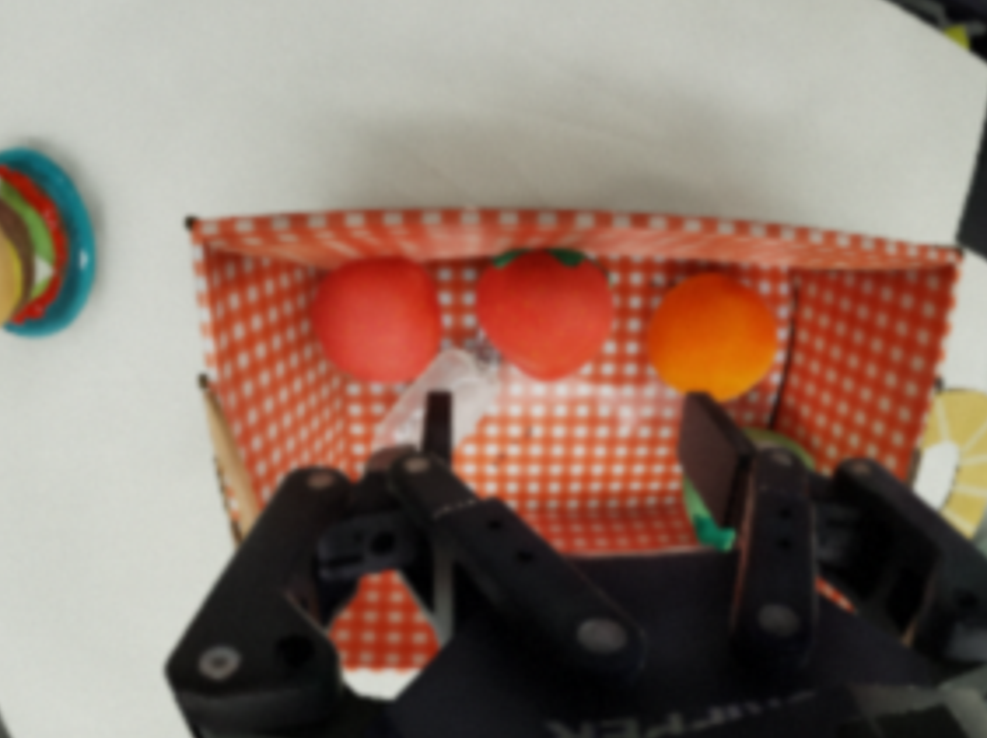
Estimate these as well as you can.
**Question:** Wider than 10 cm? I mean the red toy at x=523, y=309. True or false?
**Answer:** False

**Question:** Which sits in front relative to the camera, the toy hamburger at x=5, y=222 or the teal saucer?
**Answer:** The toy hamburger

